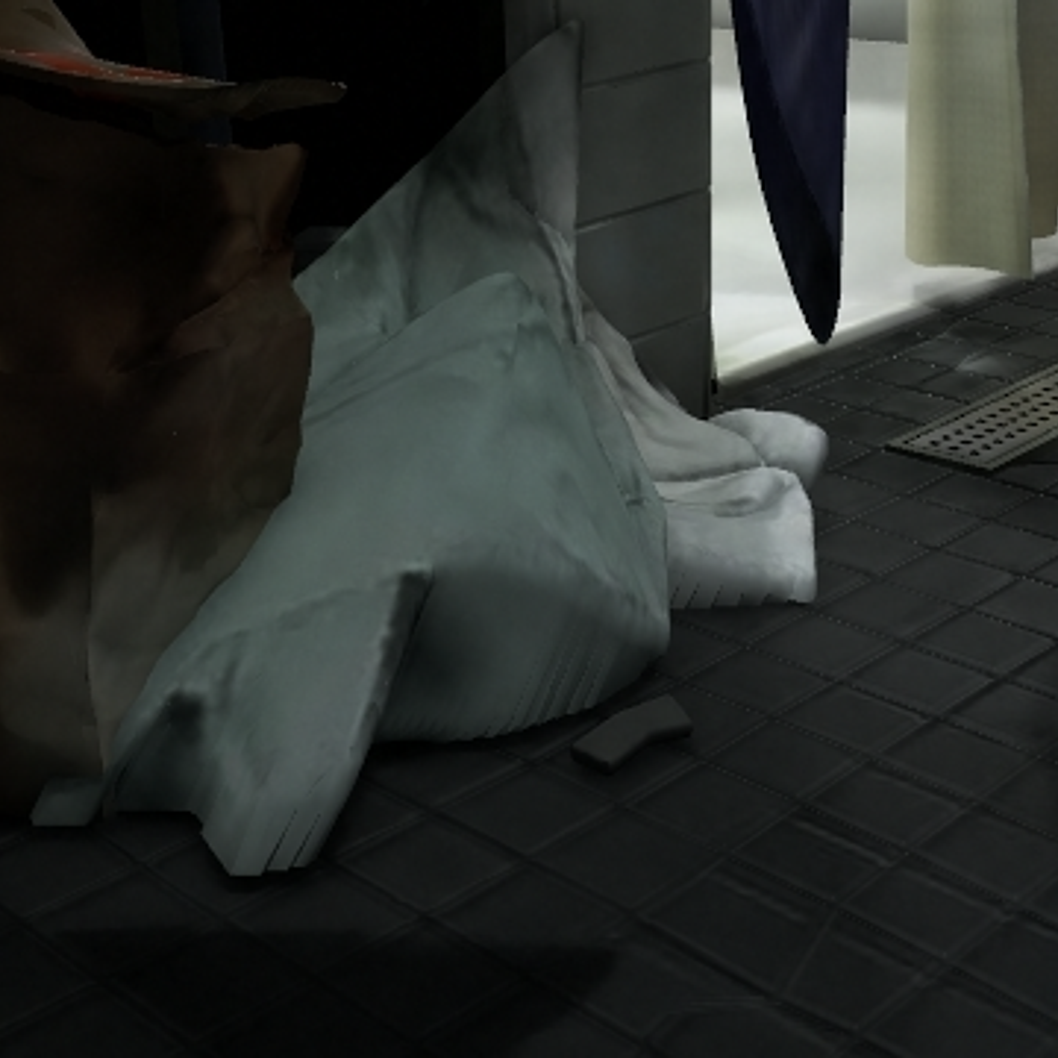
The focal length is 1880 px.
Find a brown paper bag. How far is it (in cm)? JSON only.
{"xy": [16, 371], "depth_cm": 70.9}
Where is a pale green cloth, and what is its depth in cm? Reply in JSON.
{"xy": [474, 518], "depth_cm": 78.2}
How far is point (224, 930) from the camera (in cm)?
68.3
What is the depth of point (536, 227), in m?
0.97
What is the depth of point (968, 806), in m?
0.74
